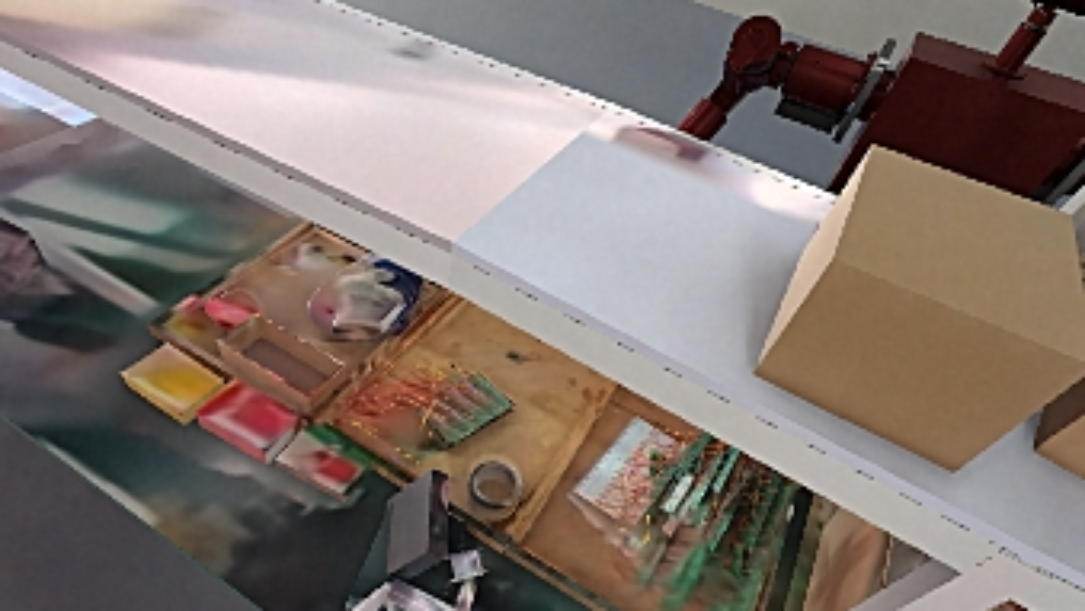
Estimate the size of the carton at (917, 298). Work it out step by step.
Physical span ≈ 25.8 cm
Edges: (806, 245), (1081, 377)
Span in pixels = √((1081 − 806)² + (377 − 245)²) = 305 px
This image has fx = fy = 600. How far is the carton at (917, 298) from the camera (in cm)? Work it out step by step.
Depth = focal length × physical span / span in pixels = 600 × 25.8 / 305 = 50.8 cm
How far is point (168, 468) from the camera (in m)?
1.021
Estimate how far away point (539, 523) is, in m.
1.034
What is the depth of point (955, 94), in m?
0.987
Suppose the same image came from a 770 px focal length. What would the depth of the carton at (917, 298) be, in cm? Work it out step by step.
Depth = focal length × physical span / span in pixels = 770 × 25.8 / 305 = 65.1 cm
